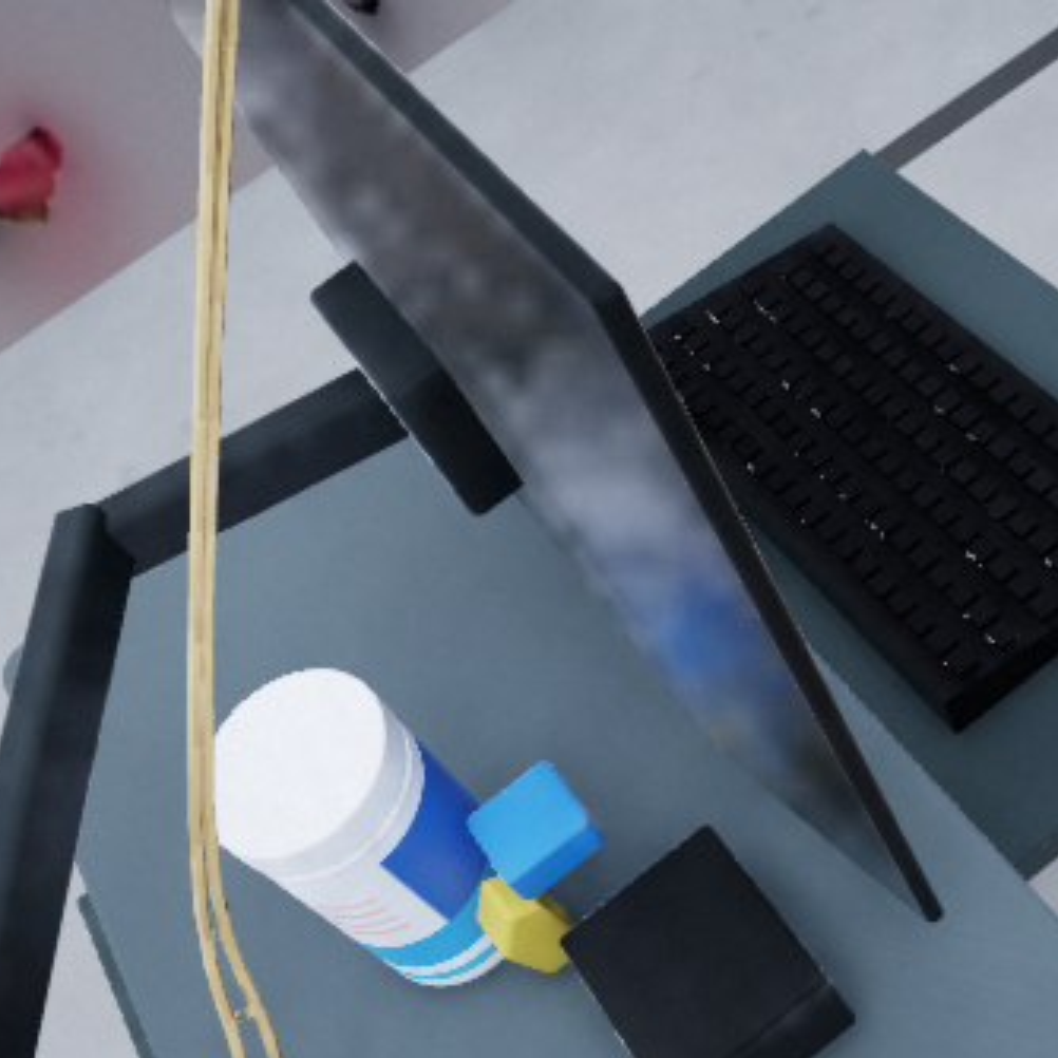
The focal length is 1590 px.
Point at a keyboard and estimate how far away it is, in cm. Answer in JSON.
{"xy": [803, 422], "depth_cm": 114.5}
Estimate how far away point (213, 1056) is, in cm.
93.5
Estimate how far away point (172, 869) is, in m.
1.020
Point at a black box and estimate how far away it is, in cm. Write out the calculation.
Position in the image: (733, 1027)
Edges: (624, 1046), (785, 921)
Span in pixels = sqrt((785 - 624)**2 + (1046 - 921)**2) = 204 px
Real span ~ 10.0 cm
Distance = focal length * real span / span in pixels = 1590 * 10.0 / 204 = 77.9 cm
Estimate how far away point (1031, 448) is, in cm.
108.7
